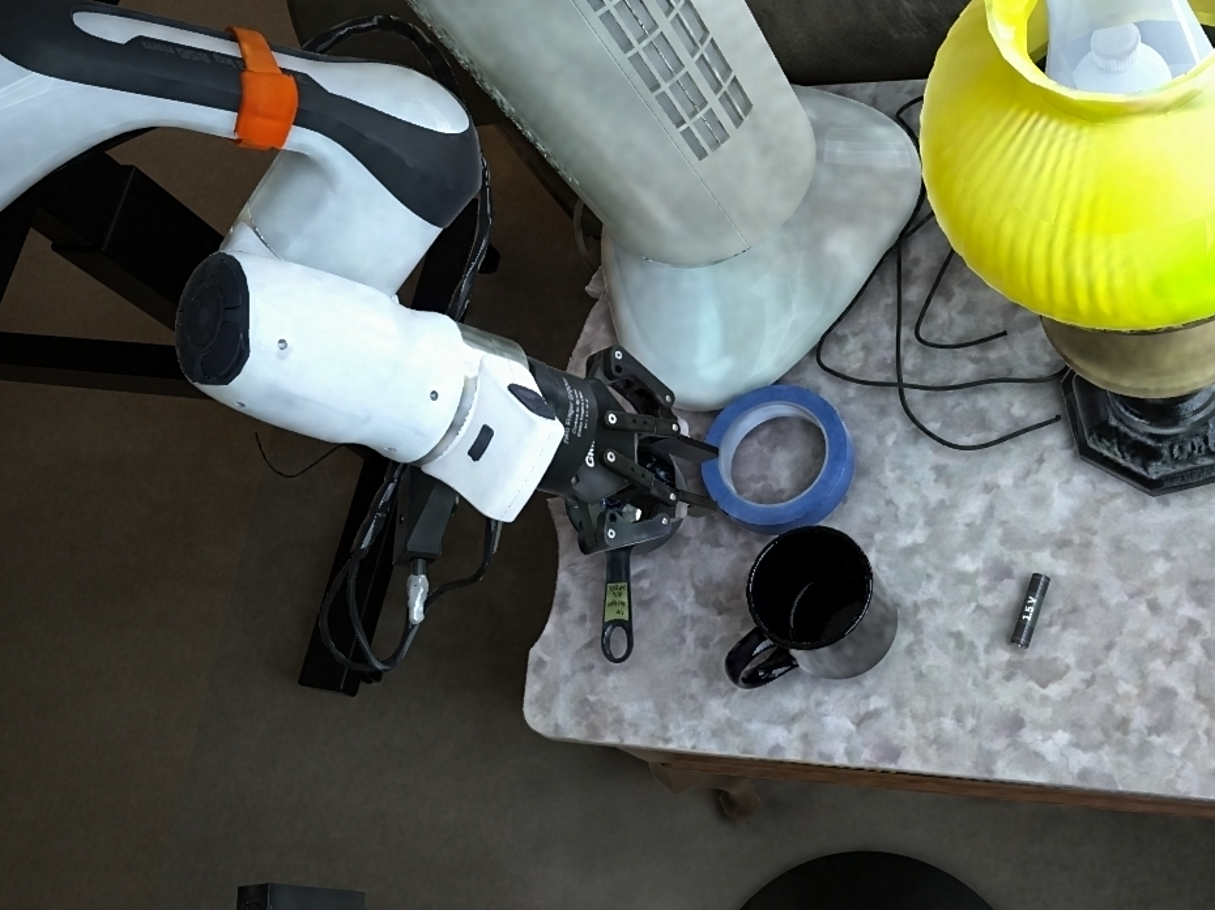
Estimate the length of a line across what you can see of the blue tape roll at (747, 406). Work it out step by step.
Actual size ≈ 10.6 cm
Opposite edges: (725, 512), (832, 406)
Size in pixels = sqrt((832 - 725)^2 + (512 - 406)^2) = 151 px
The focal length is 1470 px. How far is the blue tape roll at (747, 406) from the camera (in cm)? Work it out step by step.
Depth = focal length * actual size / size in pixels = 1470 * 10.6 / 151 = 103.2 cm
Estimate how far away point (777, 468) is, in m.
1.06
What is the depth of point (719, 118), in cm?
91.3
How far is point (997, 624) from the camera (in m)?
0.97
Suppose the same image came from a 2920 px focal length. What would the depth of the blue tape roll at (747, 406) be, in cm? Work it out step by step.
Depth = focal length * actual size / size in pixels = 2920 * 10.6 / 151 = 205.0 cm
